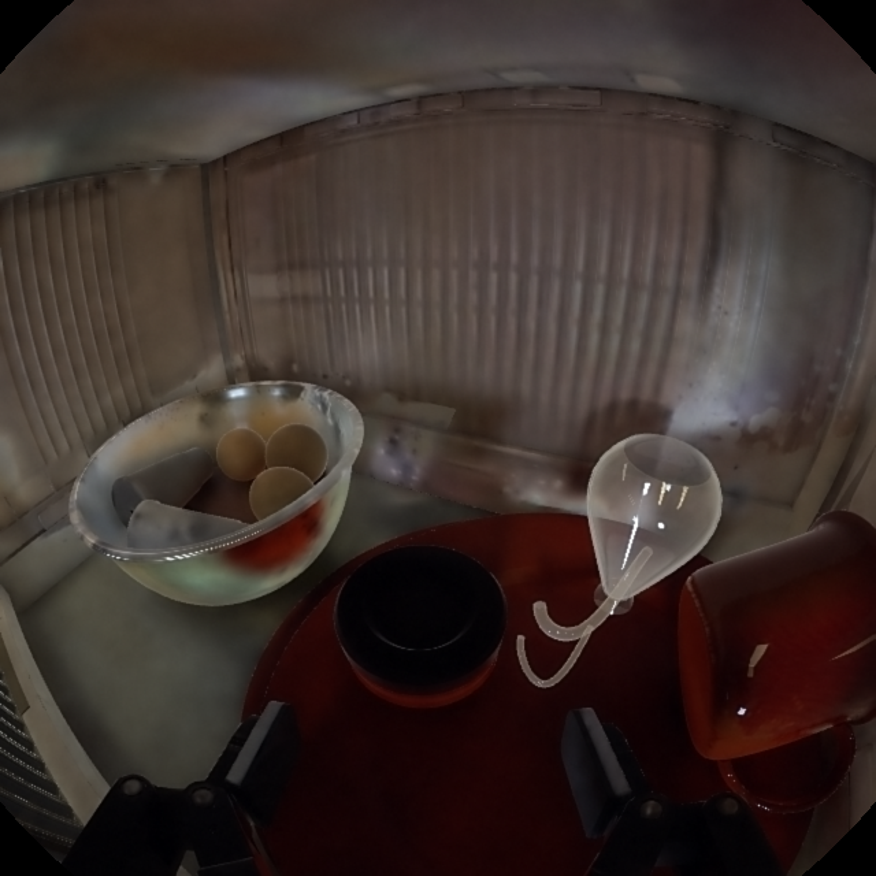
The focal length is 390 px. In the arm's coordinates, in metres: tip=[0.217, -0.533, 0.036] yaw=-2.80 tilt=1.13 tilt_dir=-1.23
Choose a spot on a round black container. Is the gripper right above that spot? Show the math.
Round black container: at (440, 594)
Spot straight below the gripper: (431, 743)
Error right in the image ≈ 0.004 m
Error up in the image ≈ 0.050 m
Image right, in the arm's axes = (cos(yaw), sin(yaw)) = (cos(-2.80), sin(-2.80)) = (-0.942, -0.335)
Image up, in the arm's axes = (-sin(yaw), cos(yaw)) = (0.335, -0.942)
Move = error right * image right + error up * image up = 0.004 * (-0.942, -0.335) + 0.050 * (0.335, -0.942) = (0.013, -0.048) m
Target = tip + move = (0.217, -0.533) + (0.013, -0.048) = (0.230, -0.581) m
Length of the move = sqrt(0.013^2 + (-0.048)^2) = 0.050 m
Lined up (within 0.02 m)? 0.050 >= 0.02, so no
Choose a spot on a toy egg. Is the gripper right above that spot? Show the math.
Toy egg: at (244, 453)
Spot straight below the gripper: (431, 743)
Error right in the image ≈ -0.124 m
Error up in the image ≈ 0.151 m
Image right, in the arm's axes = (cos(yaw), sin(yaw)) = (cos(-2.80), sin(-2.80)) = (-0.942, -0.335)
Image up, in the arm's axes = (-sin(yaw), cos(yaw)) = (0.335, -0.942)
Move = error right * image right + error up * image up = -0.124 * (-0.942, -0.335) + 0.151 * (0.335, -0.942) = (0.167, -0.101) m
Target = tip + move = (0.217, -0.533) + (0.167, -0.101) = (0.384, -0.634) m
Length of the move = sqrt(0.167^2 + (-0.101)^2) = 0.195 m
Lined up (within 0.02 m)? 0.195 >= 0.02, so no
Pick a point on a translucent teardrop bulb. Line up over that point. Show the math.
Translucent teardrop bulb: at (652, 483)
Spot straight below the gripper: (431, 743)
Error right in the image ≈ 0.083 m
Error up in the image ≈ 0.057 m
Image right, in the arm's axes = (cos(yaw), sin(yaw)) = (cos(-2.80), sin(-2.80)) = (-0.942, -0.335)
Image up, in the arm's axes = (-sin(yaw), cos(yaw)) = (0.335, -0.942)
Move = error right * image right + error up * image up = 0.083 * (-0.942, -0.335) + 0.057 * (0.335, -0.942) = (-0.059, -0.081) m
Target = tip + move = (0.217, -0.533) + (-0.059, -0.081) = (0.158, -0.614) m
Length of the move = sqrt((-0.059)^2 + (-0.081)^2) = 0.100 m
Lined up before the move (within 0.02 m)? 0.100 >= 0.02, so no
